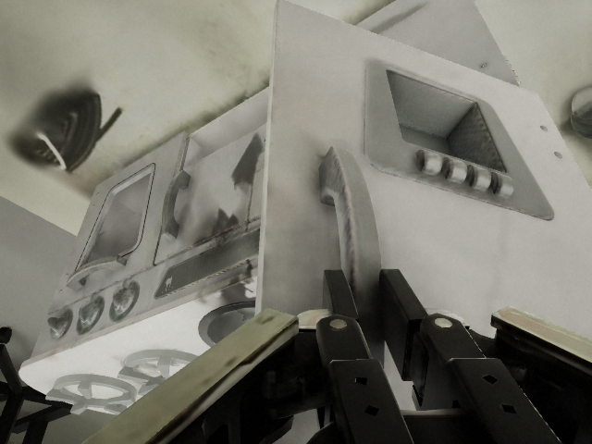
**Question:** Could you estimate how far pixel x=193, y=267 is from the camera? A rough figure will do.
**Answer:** 58 centimeters

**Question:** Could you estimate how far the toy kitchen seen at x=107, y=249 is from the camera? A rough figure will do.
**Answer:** 77 centimeters

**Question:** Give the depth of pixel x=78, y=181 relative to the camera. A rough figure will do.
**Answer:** 103 centimeters

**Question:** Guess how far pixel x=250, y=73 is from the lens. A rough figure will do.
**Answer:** 82 centimeters

